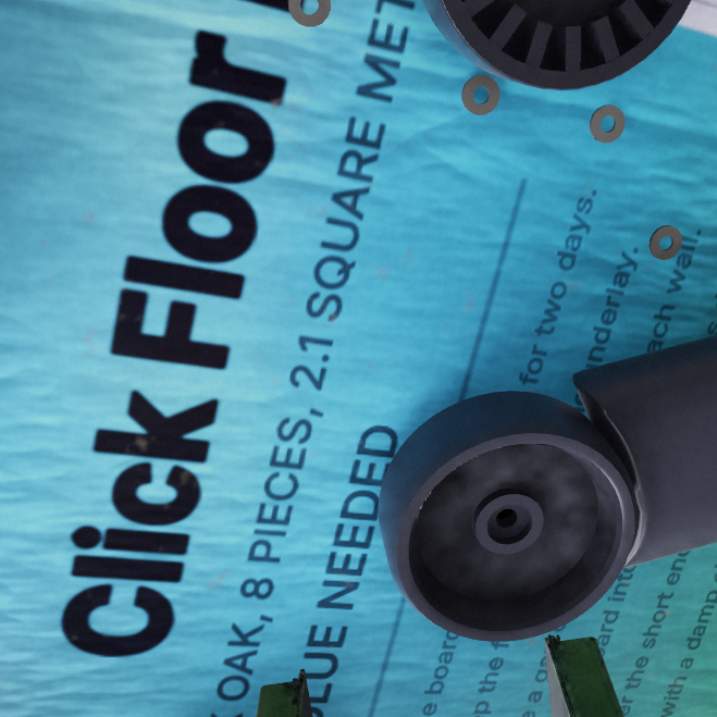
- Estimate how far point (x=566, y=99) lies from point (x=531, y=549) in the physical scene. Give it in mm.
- About 116 mm
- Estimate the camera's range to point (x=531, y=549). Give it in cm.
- About 25.5 cm
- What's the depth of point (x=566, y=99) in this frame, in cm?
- About 23.4 cm
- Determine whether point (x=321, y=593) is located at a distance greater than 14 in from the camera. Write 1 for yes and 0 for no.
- 0
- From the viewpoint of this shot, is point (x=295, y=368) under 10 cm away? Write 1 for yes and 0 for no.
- 0
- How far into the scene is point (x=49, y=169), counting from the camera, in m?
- About 0.214 m
